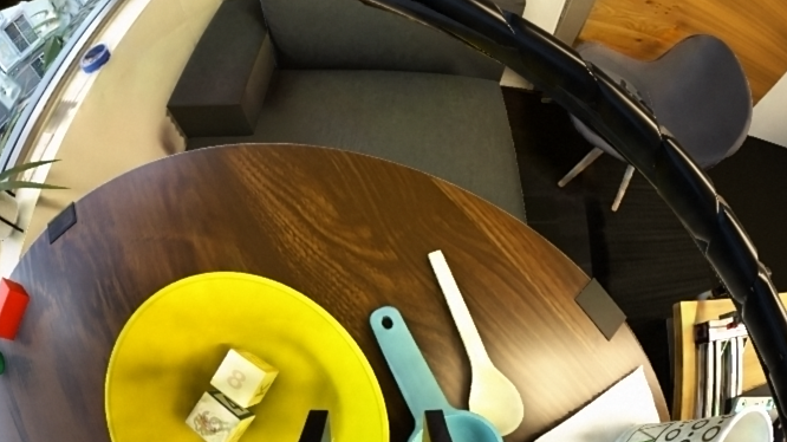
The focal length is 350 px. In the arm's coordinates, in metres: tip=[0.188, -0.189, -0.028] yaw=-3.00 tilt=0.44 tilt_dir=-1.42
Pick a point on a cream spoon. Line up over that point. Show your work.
Cream spoon: at (490, 390)
Going straight down, the gripper lands at: (376, 410)
Gap right in the picture ~ 0.079 m
Gap up in the picture ~ 0.000 m
Picture right, in the arm's axes = (cos(yaw), sin(yaw)) = (cos(-3.00), sin(-3.00)) = (-0.990, -0.141)
Picture up, in the arm's axes = (-sin(yaw), cos(yaw)) = (0.141, -0.990)
Move = gap right * picture right + gap up * picture up = 0.079 * (-0.990, -0.141) + 0.000 * (0.141, -0.990) = (-0.078, -0.011) m
Goal = tip + move = (0.188, -0.189) + (-0.078, -0.011) = (0.110, -0.200) m
Distance to move = sqrt((-0.078)**2 + (-0.011)**2) = 0.079 m
Lined up already (within 0.02 m)? 0.079 >= 0.02, so no
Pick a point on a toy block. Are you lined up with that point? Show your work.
Toy block: at (221, 416)
Going straight down, the gripper lands at: (376, 410)
Gap right in the picture ~ -0.098 m
Gap up in the picture ~ -0.018 m
Picture right, in the arm's axes = (cos(yaw), sin(yaw)) = (cos(-3.00), sin(-3.00)) = (-0.990, -0.141)
Picture up, in the arm's axes = (-sin(yaw), cos(yaw)) = (0.141, -0.990)
Move = gap right * picture right + gap up * picture up = -0.098 * (-0.990, -0.141) + (-0.018) * (0.141, -0.990) = (0.094, 0.032) m
Goal = tip + move = (0.188, -0.189) + (0.094, 0.032) = (0.282, -0.157) m
Distance to move = sqrt(0.094**2 + 0.032**2) = 0.099 m
Lined up (within 0.02 m)? 0.099 >= 0.02, so no
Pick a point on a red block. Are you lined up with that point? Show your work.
Red block: at (13, 301)
Going straight down, the gripper lands at: (376, 410)
Gap right in the picture ~ -0.375 m
Gap up in the picture ~ 0.017 m
Picture right, in the arm's axes = (cos(yaw), sin(yaw)) = (cos(-3.00), sin(-3.00)) = (-0.990, -0.141)
Picture up, in the arm's axes = (-sin(yaw), cos(yaw)) = (0.141, -0.990)
Move = gap right * picture right + gap up * picture up = -0.375 * (-0.990, -0.141) + 0.017 * (0.141, -0.990) = (0.374, 0.036) m
Goal = tip + move = (0.188, -0.189) + (0.374, 0.036) = (0.562, -0.153) m
Distance to move = sqrt(0.374**2 + 0.036**2) = 0.376 m
Lined up (within 0.02 m)? 0.376 >= 0.02, so no
